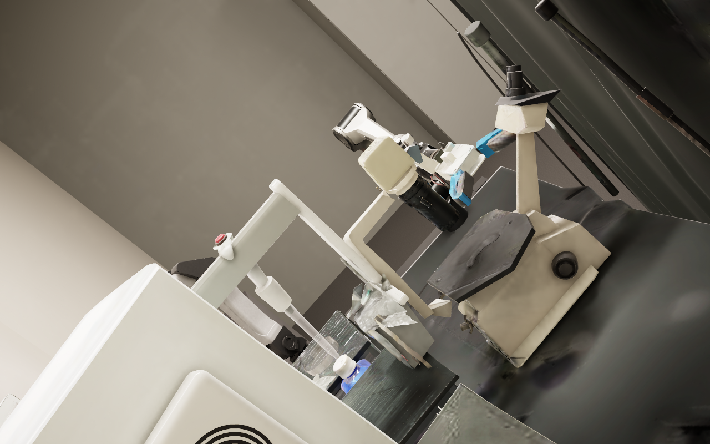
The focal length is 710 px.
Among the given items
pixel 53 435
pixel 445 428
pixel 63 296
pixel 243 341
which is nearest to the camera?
pixel 53 435

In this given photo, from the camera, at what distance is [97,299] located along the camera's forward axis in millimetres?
2698

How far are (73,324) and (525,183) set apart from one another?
1.61 meters

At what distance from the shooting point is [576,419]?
1.07 meters

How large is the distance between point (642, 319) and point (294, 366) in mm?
804

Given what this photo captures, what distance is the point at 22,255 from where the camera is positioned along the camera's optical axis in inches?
98.03

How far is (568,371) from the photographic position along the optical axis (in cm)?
115.5

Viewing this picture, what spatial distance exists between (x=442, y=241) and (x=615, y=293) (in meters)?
0.70

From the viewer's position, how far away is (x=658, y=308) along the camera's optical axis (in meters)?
1.09

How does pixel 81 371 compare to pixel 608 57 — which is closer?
pixel 81 371

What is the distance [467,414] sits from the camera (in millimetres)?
1009

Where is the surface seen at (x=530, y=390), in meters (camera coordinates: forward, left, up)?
(1.193, -0.294, -0.283)

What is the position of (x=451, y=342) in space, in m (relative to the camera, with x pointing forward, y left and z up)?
(1.491, -0.203, -0.251)

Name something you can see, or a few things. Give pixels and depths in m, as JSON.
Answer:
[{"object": "beige microscope", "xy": [525, 276], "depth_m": 1.243}, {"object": "white pipette", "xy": [275, 299], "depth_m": 1.180}]

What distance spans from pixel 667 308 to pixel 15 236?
232.7cm

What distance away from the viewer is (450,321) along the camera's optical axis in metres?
1.55

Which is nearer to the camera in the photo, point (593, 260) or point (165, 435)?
point (165, 435)

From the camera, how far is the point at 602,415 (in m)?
1.03
